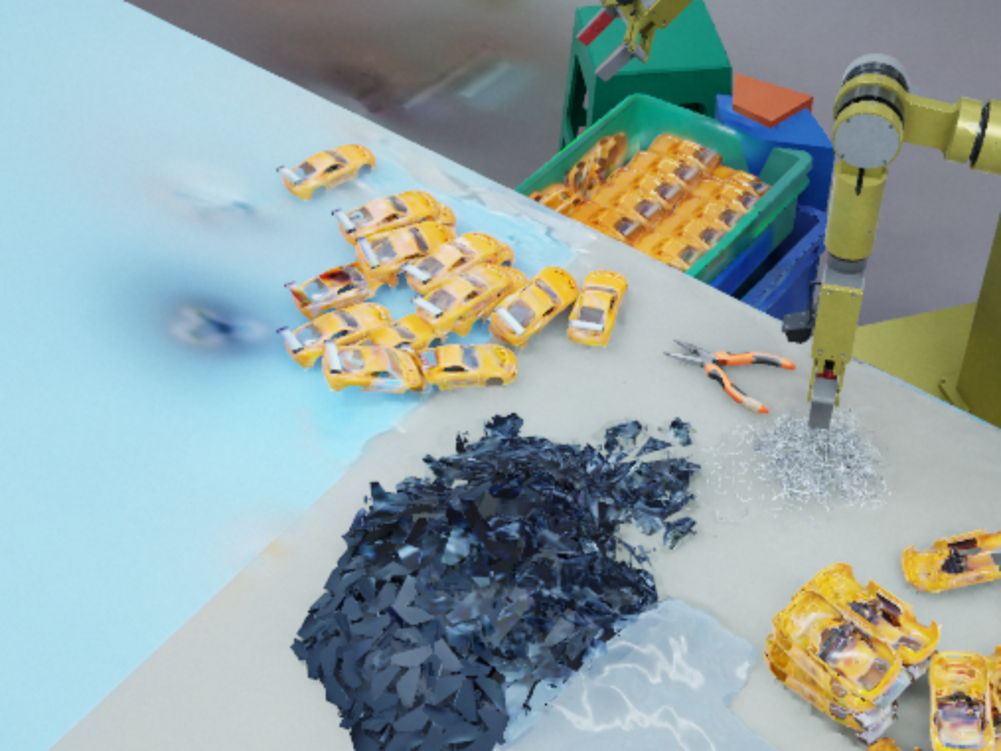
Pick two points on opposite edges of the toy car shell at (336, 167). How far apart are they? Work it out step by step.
Actual size ≈ 13.1 cm
Opposite edges: (284, 186), (373, 154)
Apparent size = sqrt((373 - 284)^2 + (186 - 154)^2) = 95 px
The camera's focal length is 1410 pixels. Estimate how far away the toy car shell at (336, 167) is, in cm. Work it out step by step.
Distance from the camera = focal length * actual size / apparent size = 1410 * 13.1 / 95 = 194.4 cm
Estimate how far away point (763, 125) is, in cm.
235.3
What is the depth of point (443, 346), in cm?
163.7
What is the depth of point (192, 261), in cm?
178.4
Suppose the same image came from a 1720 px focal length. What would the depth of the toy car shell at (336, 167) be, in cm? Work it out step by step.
Distance from the camera = focal length * actual size / apparent size = 1720 * 13.1 / 95 = 237.2 cm
